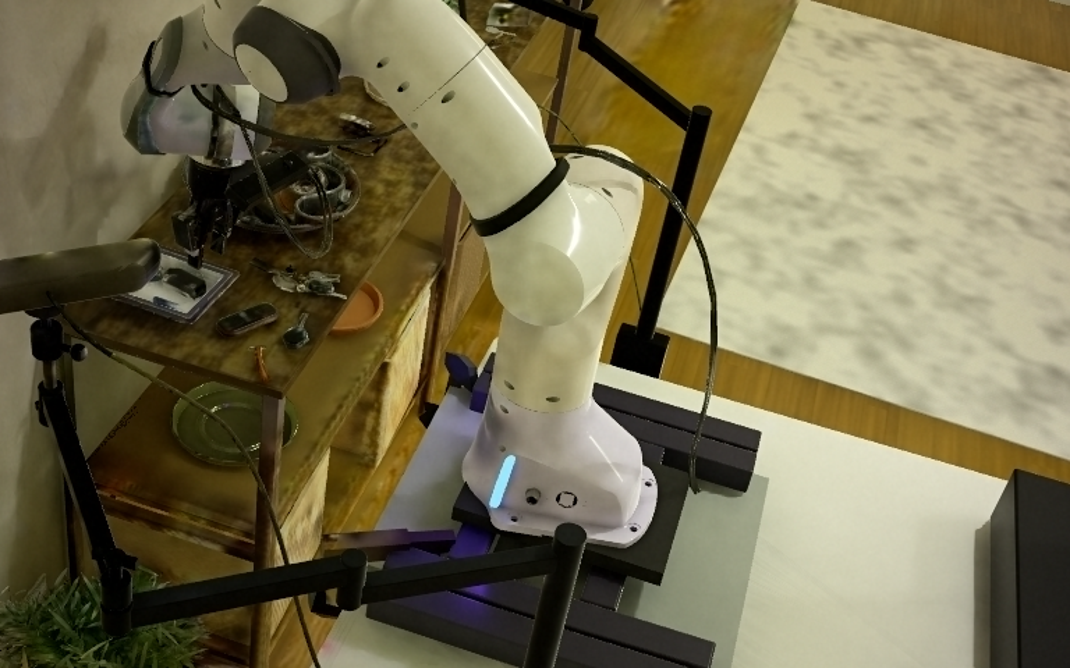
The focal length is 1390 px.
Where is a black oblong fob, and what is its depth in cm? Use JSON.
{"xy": [197, 287], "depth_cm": 198.6}
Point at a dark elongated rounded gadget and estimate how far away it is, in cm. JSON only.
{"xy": [247, 316], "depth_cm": 196.2}
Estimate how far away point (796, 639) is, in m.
1.543
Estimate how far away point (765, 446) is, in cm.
179.9
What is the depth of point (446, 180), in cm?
299.8
